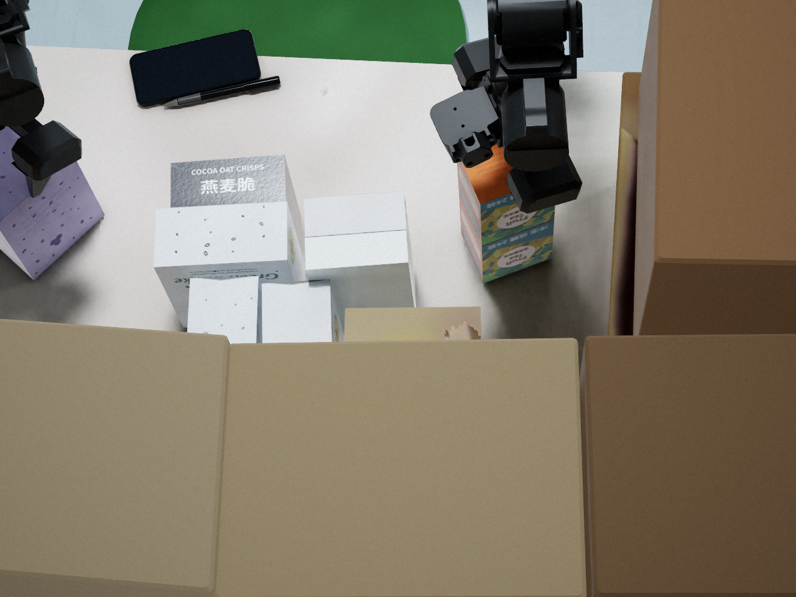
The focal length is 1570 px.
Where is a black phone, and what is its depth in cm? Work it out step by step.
Pixel: (181, 62)
Opposite edges: (133, 82), (256, 53)
Apparent span = √((256 - 133)² + (82 - 53)²) = 126 px
Physical span ≈ 15.0 cm
Depth = focal length · physical span / apparent span = 1570 · 15.0 / 126 = 186.9 cm
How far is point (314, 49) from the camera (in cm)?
224.5
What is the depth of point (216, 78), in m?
1.86
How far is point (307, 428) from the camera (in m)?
1.23
